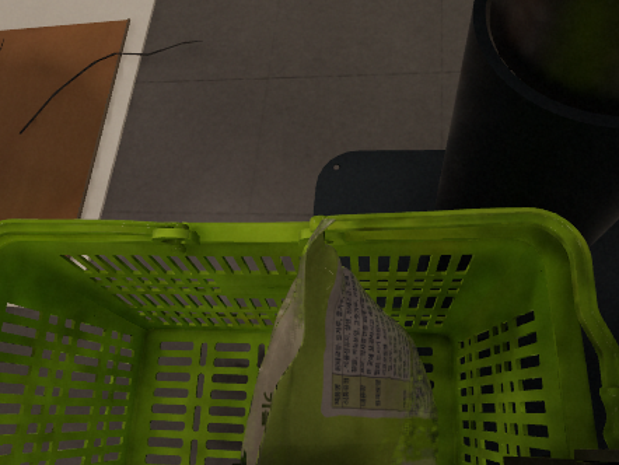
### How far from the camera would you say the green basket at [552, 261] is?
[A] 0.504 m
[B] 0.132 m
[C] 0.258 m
C

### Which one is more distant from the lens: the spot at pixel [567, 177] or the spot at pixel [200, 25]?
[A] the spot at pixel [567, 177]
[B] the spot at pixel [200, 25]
B

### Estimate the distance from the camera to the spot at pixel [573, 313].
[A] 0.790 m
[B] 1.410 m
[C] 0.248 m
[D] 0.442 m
C

